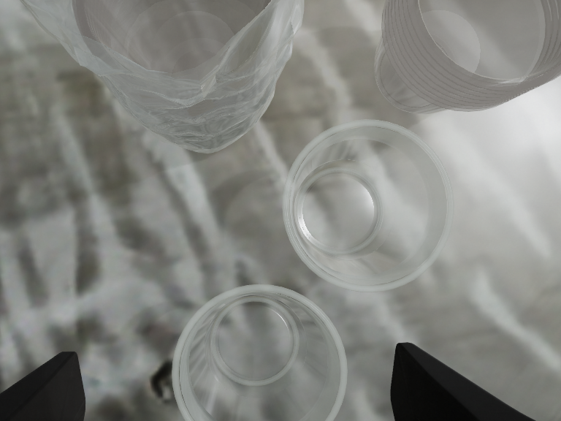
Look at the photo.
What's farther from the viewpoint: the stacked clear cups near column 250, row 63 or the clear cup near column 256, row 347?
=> the clear cup
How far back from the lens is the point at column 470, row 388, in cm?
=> ~8.6cm
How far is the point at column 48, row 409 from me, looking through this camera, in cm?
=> ~8.9cm
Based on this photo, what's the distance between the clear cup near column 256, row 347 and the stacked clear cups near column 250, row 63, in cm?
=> ~12.0cm
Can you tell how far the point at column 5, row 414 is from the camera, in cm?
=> ~7.7cm
